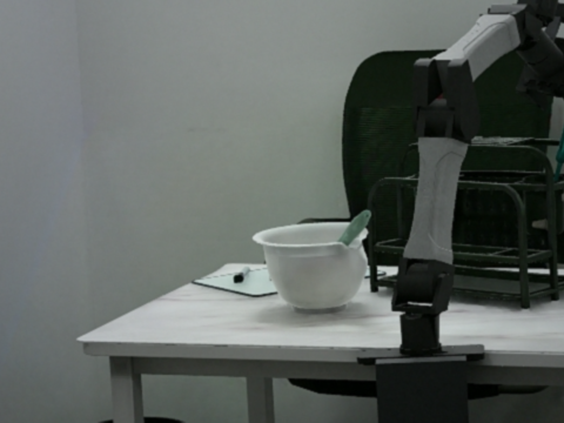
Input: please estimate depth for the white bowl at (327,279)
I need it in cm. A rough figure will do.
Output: About 429 cm.
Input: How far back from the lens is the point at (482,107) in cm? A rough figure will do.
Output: Approximately 543 cm.
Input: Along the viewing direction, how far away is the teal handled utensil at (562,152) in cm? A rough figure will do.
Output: 436 cm or so.
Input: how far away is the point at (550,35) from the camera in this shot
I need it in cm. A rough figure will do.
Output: That's 427 cm.
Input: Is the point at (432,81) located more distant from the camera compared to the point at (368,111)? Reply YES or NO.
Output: NO
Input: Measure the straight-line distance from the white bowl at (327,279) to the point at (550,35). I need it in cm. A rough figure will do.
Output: I'd say 56 cm.
